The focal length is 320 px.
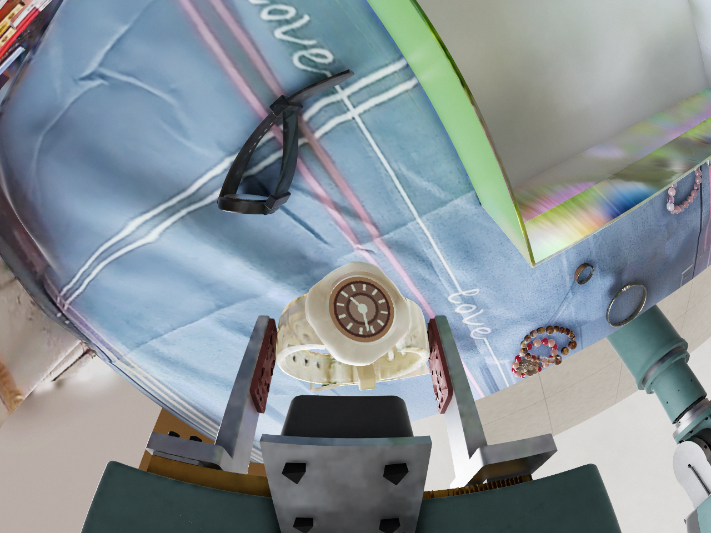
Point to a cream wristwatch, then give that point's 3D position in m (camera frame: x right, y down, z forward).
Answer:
[336, 321], at (-0.007, 0.020, 0.116)

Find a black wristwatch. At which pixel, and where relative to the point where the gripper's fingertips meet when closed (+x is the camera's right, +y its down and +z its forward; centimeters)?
(290, 161), offset (-3.6, -9.1, 3.5)

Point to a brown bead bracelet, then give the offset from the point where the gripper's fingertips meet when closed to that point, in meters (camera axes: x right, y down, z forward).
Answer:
(571,337), offset (0.229, 0.045, 0.137)

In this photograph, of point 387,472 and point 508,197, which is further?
point 508,197

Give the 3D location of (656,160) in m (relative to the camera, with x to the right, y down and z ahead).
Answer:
(0.191, -0.067, 0.131)

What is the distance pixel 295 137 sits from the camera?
0.582ft

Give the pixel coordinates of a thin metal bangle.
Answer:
[634, 313]

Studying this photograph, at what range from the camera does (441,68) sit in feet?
0.37

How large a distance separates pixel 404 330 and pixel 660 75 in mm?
280

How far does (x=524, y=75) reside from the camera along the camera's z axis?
0.16 m

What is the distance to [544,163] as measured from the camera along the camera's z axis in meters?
0.19

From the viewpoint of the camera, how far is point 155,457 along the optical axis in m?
0.07

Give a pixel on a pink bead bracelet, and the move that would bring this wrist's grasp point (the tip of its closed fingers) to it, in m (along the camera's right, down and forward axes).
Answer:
[681, 207], offset (0.318, -0.086, 0.050)

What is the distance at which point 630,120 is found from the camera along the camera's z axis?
162 millimetres

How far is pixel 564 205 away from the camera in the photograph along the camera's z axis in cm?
16.0

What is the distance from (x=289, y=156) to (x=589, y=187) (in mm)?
183

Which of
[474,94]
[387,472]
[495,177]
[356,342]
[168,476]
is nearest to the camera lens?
[387,472]

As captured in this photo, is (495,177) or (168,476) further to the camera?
(495,177)

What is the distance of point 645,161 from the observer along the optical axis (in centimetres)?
13.8

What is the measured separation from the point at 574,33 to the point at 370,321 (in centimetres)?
22.1

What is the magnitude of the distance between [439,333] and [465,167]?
4.68 inches

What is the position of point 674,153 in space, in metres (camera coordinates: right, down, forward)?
(0.205, -0.073, 0.124)
